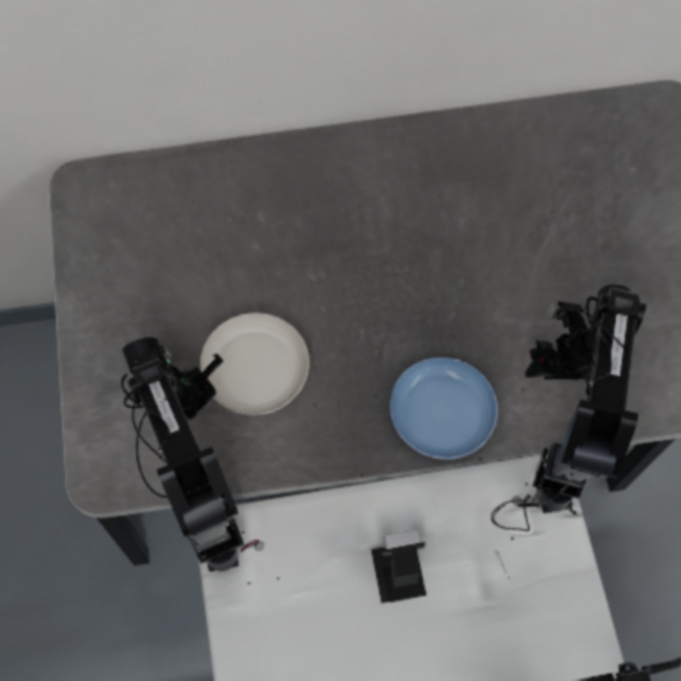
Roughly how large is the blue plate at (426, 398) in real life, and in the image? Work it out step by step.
True size: about 19.8 cm
Edge pixels: (390, 408), (497, 408)
Apparent size = 497 - 390 = 107 px
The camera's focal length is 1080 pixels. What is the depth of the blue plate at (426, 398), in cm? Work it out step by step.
Distance from the camera = focal length * true size / apparent size = 1080 * 19.8 / 107 = 199.9 cm
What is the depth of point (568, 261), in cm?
215.0
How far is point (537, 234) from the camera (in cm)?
217.5
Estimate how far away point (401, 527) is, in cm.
193.1
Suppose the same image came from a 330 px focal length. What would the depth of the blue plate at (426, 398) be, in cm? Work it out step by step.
Distance from the camera = focal length * true size / apparent size = 330 * 19.8 / 107 = 61.1 cm
